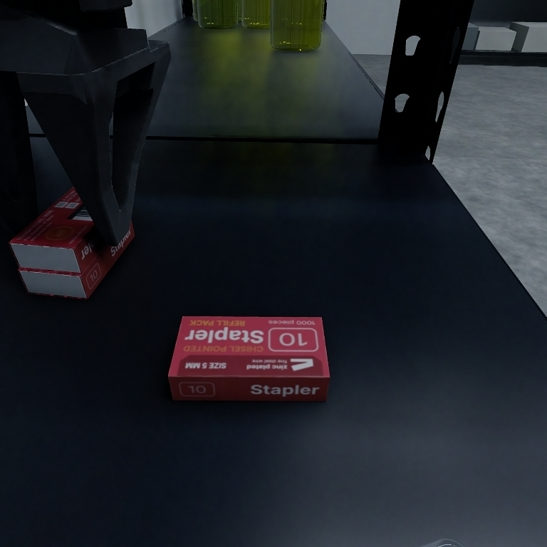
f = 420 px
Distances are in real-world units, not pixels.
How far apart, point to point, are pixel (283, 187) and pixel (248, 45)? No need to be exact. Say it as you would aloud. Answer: Fifty-five centimetres.
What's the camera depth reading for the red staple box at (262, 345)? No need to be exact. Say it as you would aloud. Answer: Fourteen centimetres.
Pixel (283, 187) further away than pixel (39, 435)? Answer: Yep.
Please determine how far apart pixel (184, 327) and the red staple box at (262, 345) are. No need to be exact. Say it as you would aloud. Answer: Three centimetres.
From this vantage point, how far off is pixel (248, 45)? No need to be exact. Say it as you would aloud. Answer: Seventy-one centimetres.
